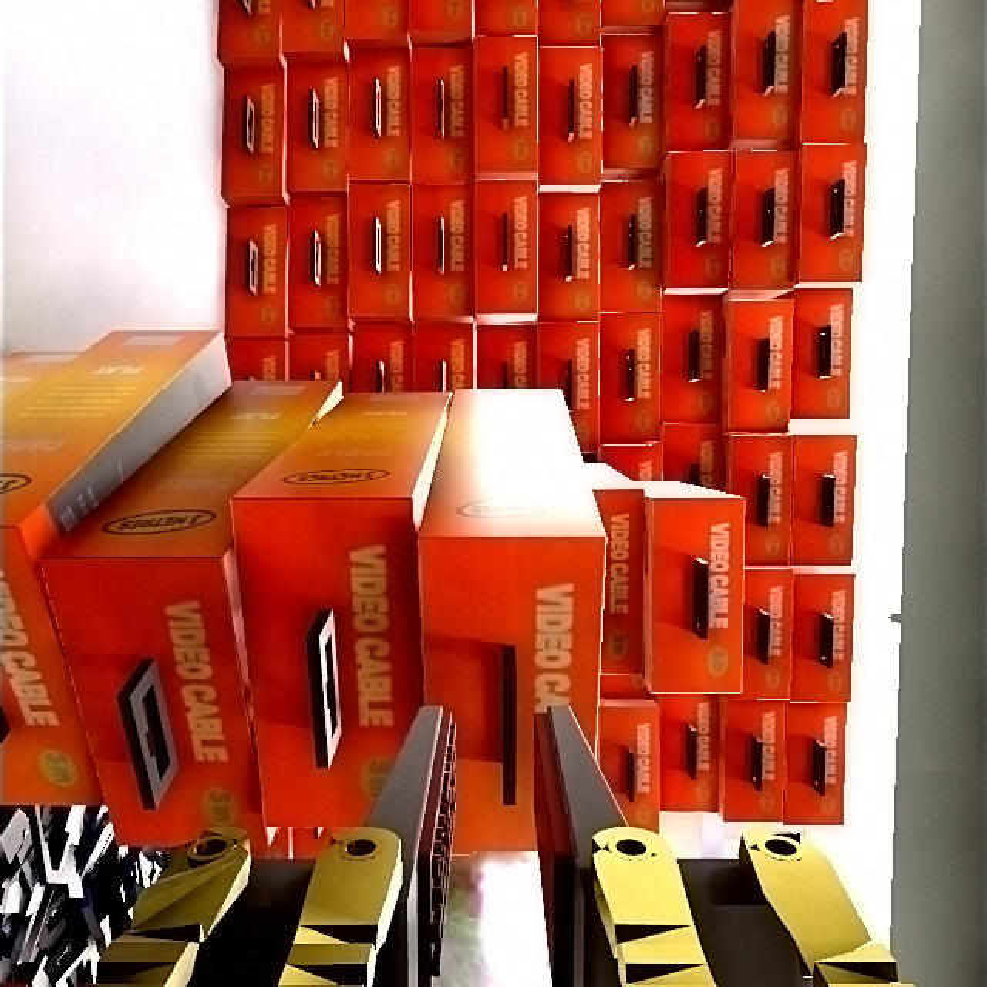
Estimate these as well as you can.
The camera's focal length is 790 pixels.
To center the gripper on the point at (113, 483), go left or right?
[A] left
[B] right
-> [A] left
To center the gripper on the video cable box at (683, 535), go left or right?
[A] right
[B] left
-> [A] right
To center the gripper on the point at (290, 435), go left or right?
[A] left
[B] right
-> [A] left
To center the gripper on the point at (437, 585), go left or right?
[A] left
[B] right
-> [A] left
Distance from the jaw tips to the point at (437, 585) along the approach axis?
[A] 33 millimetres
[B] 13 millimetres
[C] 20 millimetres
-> [A] 33 millimetres
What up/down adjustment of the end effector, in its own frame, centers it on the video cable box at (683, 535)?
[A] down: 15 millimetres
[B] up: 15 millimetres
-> [B] up: 15 millimetres
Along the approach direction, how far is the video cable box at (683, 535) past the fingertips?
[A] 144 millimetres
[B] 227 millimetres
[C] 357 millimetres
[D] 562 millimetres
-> [B] 227 millimetres
